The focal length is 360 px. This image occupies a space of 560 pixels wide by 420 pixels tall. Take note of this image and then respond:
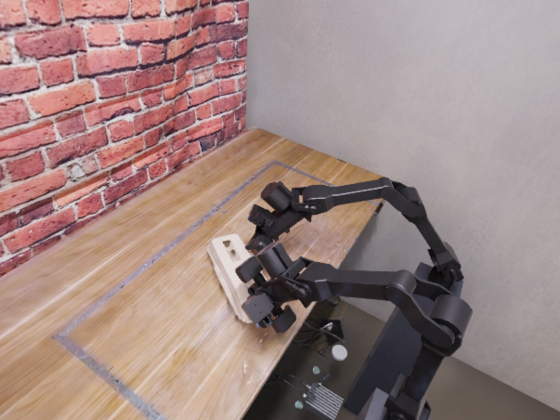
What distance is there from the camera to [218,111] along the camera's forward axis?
1525 millimetres

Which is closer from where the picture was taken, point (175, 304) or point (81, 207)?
point (175, 304)

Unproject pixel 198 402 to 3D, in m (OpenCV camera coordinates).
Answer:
(-0.177, 0.417, 0.766)

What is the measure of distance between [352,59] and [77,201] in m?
1.14

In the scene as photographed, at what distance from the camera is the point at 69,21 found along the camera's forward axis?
86.4cm

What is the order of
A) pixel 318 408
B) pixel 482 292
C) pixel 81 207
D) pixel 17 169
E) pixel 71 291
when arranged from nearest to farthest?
1. pixel 17 169
2. pixel 71 291
3. pixel 81 207
4. pixel 318 408
5. pixel 482 292

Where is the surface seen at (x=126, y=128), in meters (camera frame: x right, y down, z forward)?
(-0.488, -0.259, 1.125)

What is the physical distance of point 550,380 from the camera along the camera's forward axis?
171.8 cm

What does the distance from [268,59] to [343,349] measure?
51.64 inches

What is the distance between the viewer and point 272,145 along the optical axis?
66.47 inches

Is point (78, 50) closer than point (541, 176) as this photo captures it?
Yes

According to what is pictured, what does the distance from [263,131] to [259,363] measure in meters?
1.21

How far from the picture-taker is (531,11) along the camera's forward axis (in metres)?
1.11

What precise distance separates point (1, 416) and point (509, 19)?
1700mm

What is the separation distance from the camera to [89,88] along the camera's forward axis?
97.5 centimetres

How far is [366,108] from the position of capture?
1503 mm

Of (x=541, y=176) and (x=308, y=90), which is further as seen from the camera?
(x=308, y=90)

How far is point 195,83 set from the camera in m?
1.36

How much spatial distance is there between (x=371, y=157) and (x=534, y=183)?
615mm

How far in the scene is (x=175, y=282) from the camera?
100.1cm

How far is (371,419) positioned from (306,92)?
50.41 inches

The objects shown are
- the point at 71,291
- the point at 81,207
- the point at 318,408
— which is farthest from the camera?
the point at 318,408

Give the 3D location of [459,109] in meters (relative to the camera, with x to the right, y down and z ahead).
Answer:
(0.669, -0.376, 1.340)
